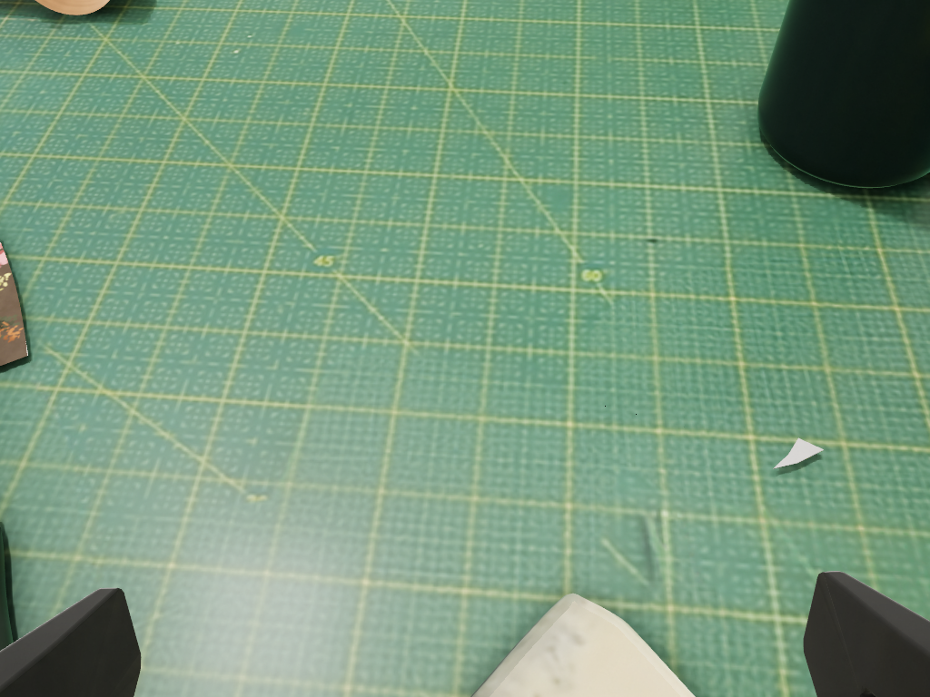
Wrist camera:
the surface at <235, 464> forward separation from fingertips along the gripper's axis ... 106 millimetres.
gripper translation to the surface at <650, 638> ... 45 millimetres right / 68 millimetres down / 61 millimetres forward.
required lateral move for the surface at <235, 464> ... Left.
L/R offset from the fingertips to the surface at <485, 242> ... 8 millimetres right.
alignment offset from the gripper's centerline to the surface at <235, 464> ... 64 millimetres left / 48 millimetres down.
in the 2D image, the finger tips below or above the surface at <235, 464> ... Below.
